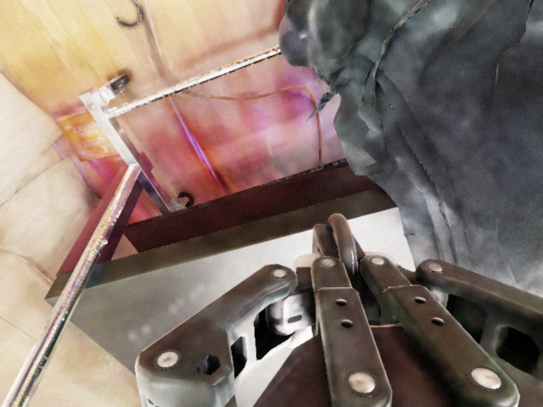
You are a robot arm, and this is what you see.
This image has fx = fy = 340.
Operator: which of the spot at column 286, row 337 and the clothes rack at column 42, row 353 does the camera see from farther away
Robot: the clothes rack at column 42, row 353
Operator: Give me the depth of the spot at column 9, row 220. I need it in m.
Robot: 0.637 m
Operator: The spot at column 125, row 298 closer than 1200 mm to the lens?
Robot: yes
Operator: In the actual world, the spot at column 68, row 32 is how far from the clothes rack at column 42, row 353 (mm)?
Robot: 628 mm
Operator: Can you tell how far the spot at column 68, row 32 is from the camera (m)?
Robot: 0.708 m
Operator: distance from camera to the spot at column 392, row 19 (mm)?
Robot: 578 mm
